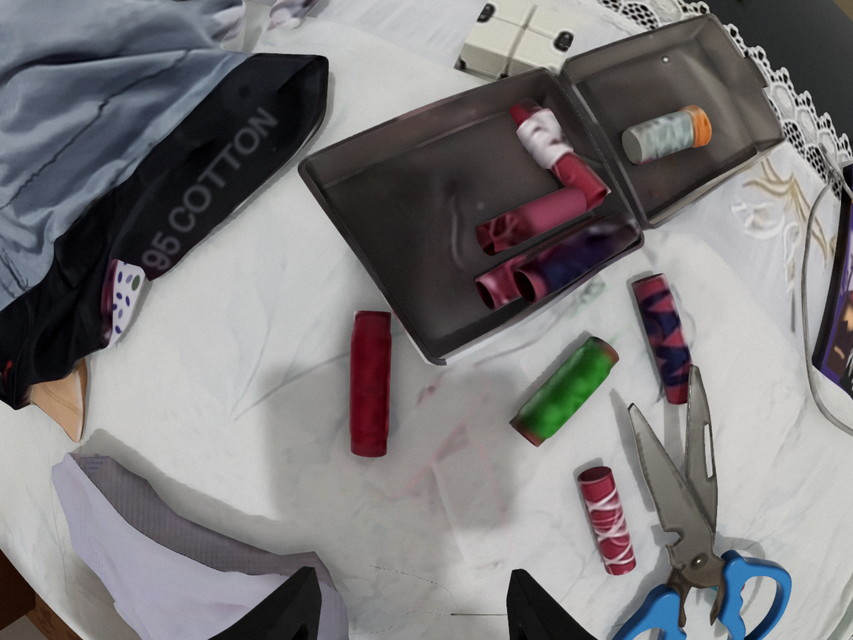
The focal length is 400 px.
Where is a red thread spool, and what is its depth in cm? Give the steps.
Location: (368, 405)
Endpoints: (367, 457), (372, 311)
Size in the image = √((372 - 367)² + (457 - 311)²) = 146 px
True size ≈ 5.7 cm
Depth = focal length × true size / size in the image = 400 × 5.7 / 146 = 15.6 cm
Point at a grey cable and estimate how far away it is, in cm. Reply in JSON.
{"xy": [842, 426], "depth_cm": 12.8}
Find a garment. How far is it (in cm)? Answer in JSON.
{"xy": [108, 281], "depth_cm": 15.0}
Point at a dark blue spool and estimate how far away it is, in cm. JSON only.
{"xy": [539, 282], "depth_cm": 11.9}
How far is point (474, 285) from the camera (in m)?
0.14
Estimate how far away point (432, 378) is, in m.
0.16
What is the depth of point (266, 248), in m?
0.17
